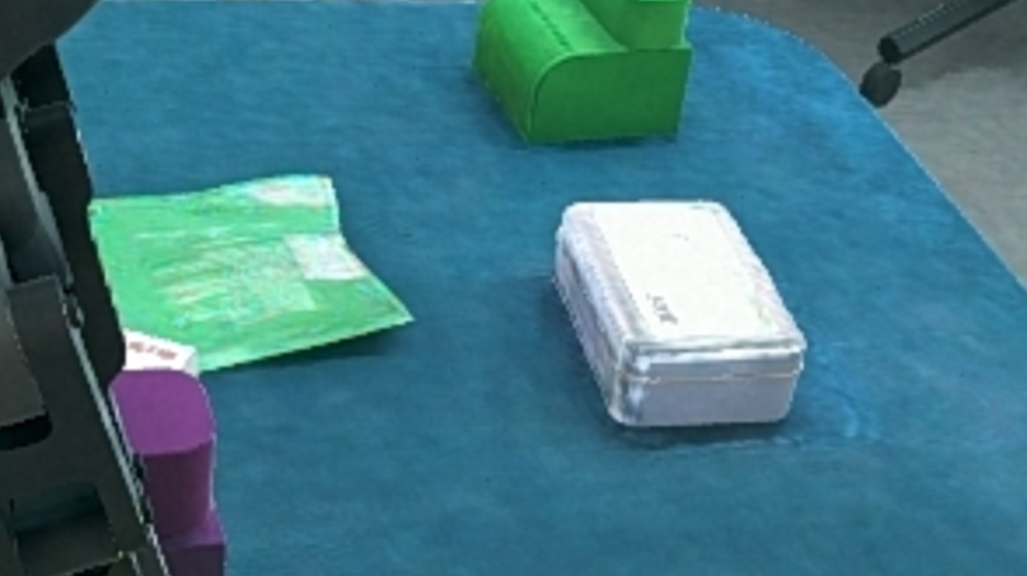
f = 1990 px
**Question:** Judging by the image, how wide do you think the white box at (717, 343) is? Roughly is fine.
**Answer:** 7cm, roughly.

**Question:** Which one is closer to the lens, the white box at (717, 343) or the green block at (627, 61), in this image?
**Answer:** That's the white box.

